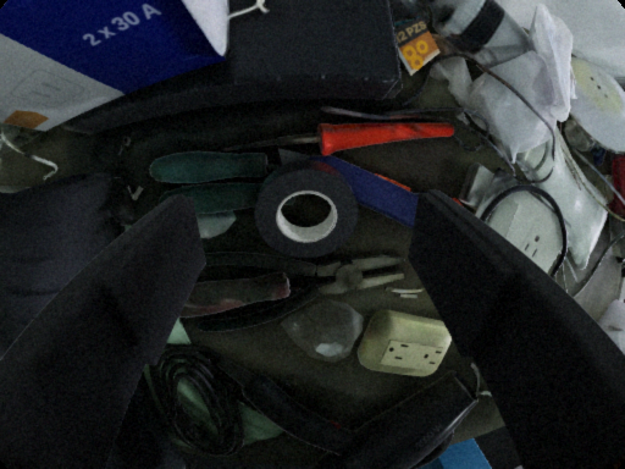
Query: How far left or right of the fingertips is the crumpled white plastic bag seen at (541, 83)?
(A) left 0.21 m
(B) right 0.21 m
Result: B
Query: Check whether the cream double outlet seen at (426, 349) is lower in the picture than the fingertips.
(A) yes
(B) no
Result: A
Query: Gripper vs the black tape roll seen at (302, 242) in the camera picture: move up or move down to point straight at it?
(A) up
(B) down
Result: B
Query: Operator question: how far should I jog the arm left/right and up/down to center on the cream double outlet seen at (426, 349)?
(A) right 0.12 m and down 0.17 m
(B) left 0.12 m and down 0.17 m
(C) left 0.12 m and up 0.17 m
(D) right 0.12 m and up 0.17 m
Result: A
